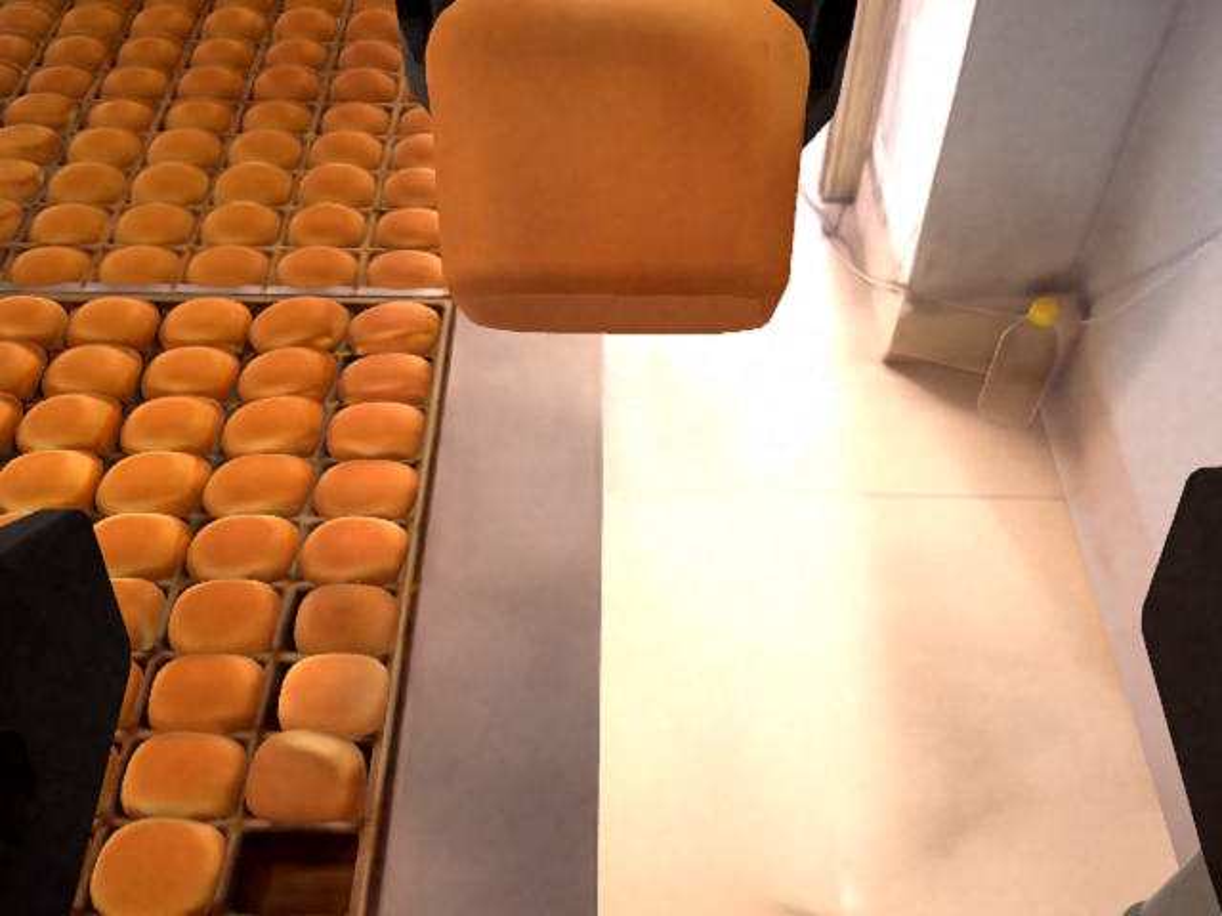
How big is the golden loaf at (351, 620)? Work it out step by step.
Actual span ≈ 5.6 cm
Endpoints: (296, 618), (397, 622)
Span in the image = √((397 - 296)² + (622 - 618)²) = 101 px
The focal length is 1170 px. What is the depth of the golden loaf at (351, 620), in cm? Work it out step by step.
Depth = focal length · actual span / span in the image = 1170 · 5.6 / 101 = 64.9 cm
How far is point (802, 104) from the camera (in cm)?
16.2
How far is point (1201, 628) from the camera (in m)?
0.075
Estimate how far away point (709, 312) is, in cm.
17.1
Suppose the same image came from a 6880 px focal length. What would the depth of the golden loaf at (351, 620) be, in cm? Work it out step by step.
Depth = focal length · actual span / span in the image = 6880 · 5.6 / 101 = 381.5 cm
